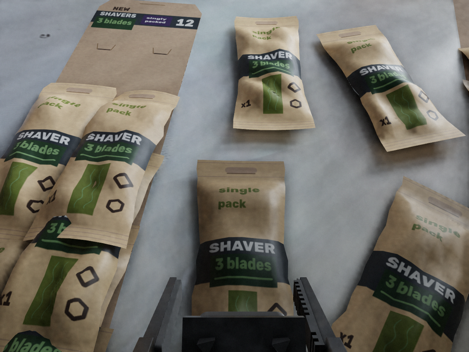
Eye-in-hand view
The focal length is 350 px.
The side offset from the fingertips to the loose brown pouch near (251, 234) works out to 0.9 cm to the right.
The side offset from the fingertips to the spot at (91, 113) works out to 11.6 cm to the left.
The side offset from the fingertips to the spot at (62, 86) works out to 15.4 cm to the left.
The side offset from the fingertips to the spot at (155, 134) works out to 6.2 cm to the left.
To bring the jaws onto the loose brown pouch near (251, 234) vertically in the wrist view, the gripper should travel 1.8 cm up.
The approach depth from the fingertips to the loose brown pouch near (251, 234) is about 3.4 cm.
To aim directly at the spot at (62, 86), the end effector must shift, in its own camera frame, up.
